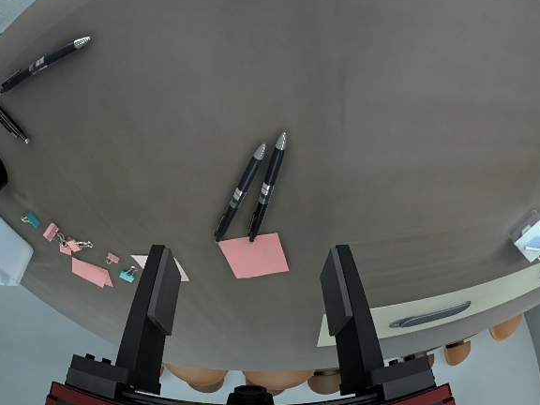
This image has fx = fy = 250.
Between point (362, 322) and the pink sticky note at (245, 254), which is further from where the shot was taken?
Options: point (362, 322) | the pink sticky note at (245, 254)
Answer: the pink sticky note at (245, 254)
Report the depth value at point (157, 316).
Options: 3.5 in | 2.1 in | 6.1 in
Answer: 3.5 in
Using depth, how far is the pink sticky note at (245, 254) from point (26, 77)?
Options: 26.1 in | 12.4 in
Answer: 12.4 in
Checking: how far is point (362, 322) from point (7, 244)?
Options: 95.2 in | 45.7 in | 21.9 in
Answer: 21.9 in
